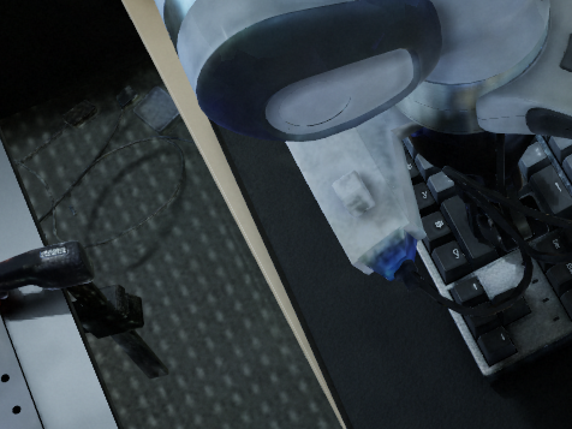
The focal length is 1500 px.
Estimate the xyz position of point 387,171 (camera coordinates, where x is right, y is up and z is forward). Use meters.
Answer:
(0.051, 0.022, 0.748)

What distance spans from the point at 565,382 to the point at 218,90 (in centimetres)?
35.5

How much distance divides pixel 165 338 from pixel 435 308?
0.945m

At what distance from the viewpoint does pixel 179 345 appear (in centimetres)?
184.3

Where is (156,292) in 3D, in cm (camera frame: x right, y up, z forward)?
(-16.1, -9.8, 188.4)

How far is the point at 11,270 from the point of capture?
1013 millimetres

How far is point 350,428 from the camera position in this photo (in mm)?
918

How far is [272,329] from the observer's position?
1829 mm

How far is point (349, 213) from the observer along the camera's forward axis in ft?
2.457

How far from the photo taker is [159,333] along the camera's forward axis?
1856mm

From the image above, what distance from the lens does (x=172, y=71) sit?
107.5cm

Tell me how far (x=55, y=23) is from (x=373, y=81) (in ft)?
4.376

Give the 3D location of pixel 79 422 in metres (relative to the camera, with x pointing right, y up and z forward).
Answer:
(-0.135, -0.137, 0.993)

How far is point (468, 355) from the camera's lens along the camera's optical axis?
3.033 feet

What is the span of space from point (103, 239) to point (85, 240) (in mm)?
24

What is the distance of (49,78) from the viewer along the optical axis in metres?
2.021
